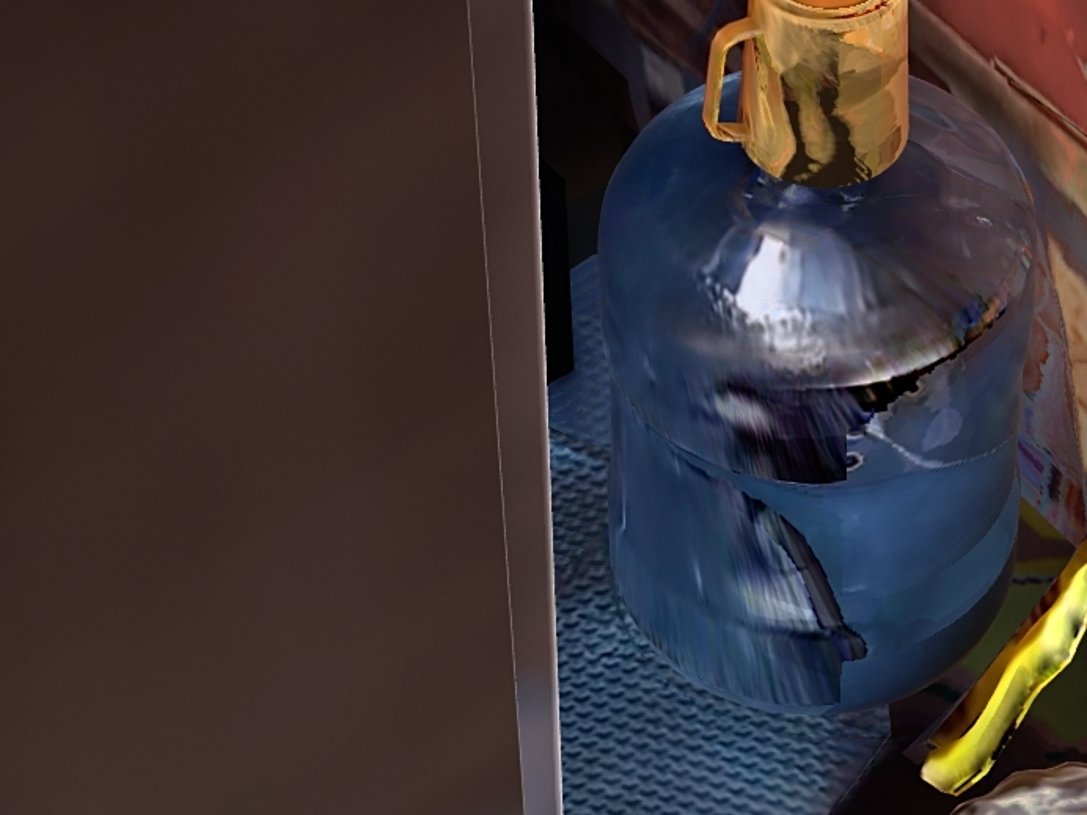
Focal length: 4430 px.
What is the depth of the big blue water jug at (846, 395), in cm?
270.5
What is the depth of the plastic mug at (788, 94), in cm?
256.2
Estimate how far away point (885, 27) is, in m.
2.490
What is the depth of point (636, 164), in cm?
266.1
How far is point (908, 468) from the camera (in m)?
2.651
